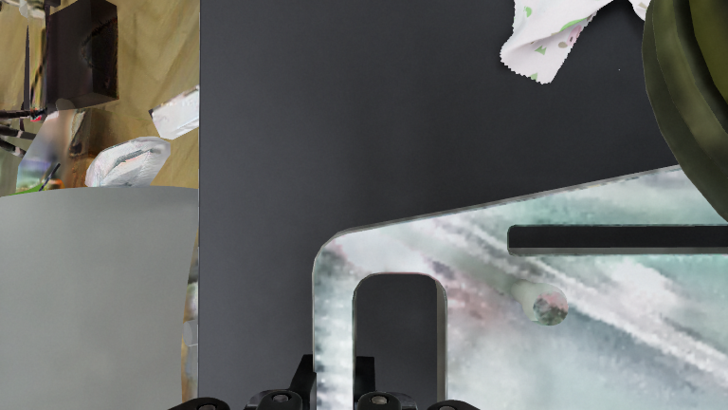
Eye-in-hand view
The distance between the lens and point 333,146 is 34.3 centimetres.
As the crow flies, point 374,305 to point 333,146 is 12.0 centimetres.
The estimated depth of point 515,51 from the camera is 26.8 centimetres.
